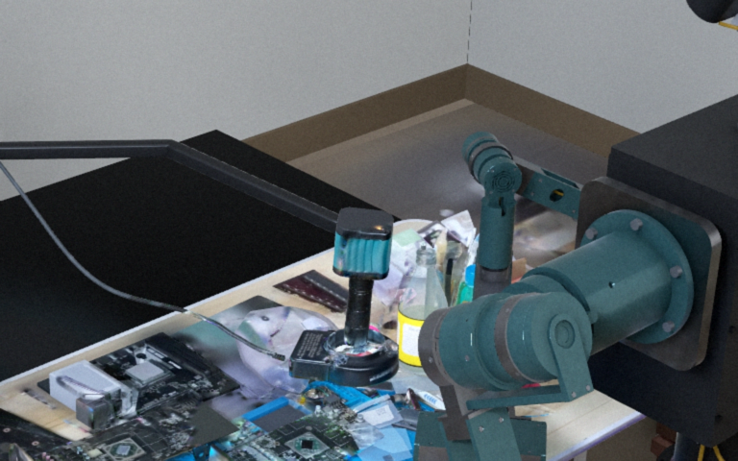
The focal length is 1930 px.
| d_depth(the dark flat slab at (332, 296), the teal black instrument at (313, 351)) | 0.57 m |
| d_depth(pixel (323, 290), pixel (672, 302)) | 0.97 m |
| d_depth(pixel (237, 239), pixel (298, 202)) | 0.81 m |
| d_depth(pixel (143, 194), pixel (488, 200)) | 0.87 m |
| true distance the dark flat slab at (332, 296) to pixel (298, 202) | 0.60 m |
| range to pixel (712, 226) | 1.75 m |
